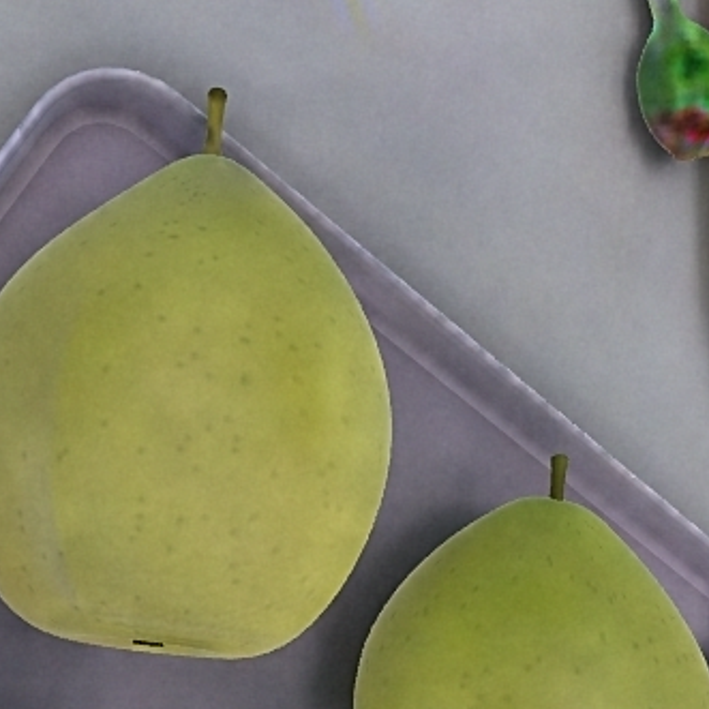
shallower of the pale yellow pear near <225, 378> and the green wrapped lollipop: the pale yellow pear
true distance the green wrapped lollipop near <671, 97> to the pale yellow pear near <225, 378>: 165 millimetres
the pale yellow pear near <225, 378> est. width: 76 millimetres
